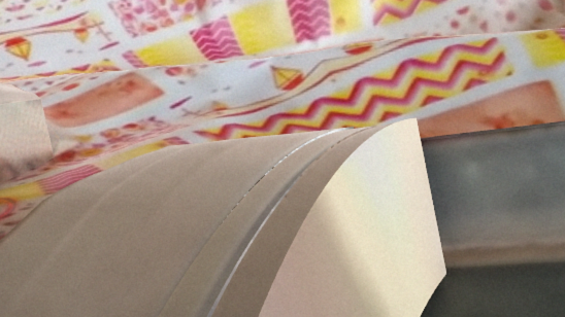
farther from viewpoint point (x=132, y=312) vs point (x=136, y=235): point (x=136, y=235)
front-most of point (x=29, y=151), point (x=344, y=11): point (x=29, y=151)
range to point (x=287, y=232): 19 centimetres
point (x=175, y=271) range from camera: 18 centimetres
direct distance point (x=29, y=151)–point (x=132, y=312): 30 centimetres
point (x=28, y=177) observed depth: 45 centimetres
